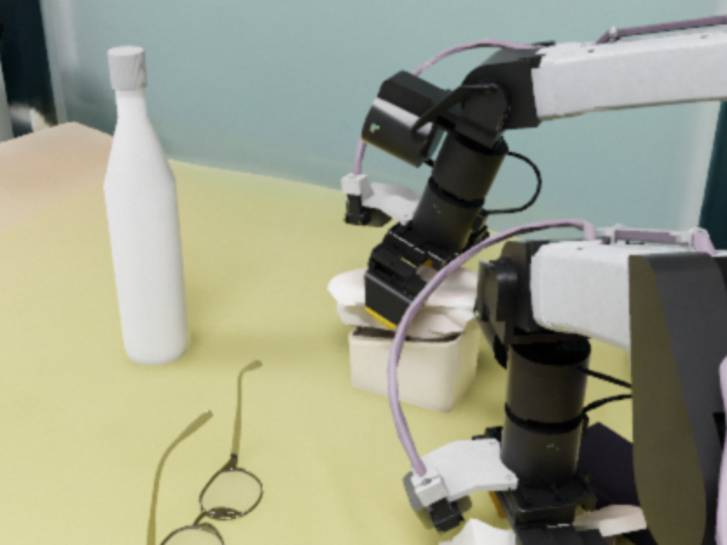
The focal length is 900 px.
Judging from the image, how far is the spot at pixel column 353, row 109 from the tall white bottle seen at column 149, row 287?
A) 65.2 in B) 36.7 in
B
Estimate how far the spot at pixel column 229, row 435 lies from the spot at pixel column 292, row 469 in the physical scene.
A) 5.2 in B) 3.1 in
B
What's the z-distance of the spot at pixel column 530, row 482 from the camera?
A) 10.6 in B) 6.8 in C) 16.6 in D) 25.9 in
D
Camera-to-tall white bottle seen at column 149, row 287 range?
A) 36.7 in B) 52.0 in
A
